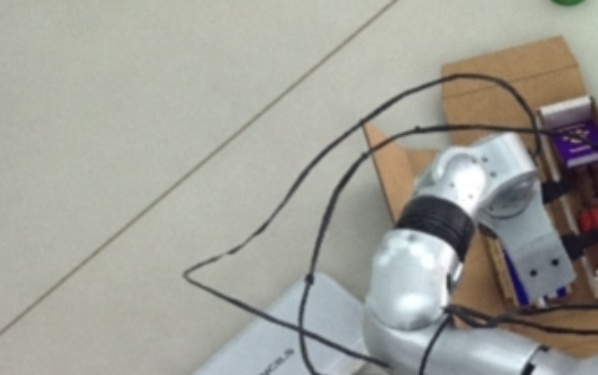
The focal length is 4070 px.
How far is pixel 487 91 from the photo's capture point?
11.732ft

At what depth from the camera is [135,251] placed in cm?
354.0

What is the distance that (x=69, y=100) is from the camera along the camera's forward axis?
142.65 inches

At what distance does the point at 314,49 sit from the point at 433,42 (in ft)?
0.349

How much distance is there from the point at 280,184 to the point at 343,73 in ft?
0.416

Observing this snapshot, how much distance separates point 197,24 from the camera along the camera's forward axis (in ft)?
11.996

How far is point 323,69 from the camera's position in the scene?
3624mm

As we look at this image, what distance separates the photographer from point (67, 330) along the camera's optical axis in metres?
3.504

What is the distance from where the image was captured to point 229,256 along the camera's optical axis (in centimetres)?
353.2

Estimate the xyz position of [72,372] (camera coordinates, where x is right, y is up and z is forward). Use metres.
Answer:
(-0.193, -0.158, 3.483)

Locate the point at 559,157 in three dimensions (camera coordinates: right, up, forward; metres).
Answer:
(0.226, 0.026, 3.533)

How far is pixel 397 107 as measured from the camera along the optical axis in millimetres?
3599

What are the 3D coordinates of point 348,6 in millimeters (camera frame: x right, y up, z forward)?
(45, 163, 3657)

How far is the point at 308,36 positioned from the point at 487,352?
60.0 centimetres

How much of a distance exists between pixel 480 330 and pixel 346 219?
0.426 metres

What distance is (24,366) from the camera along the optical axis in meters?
3.488
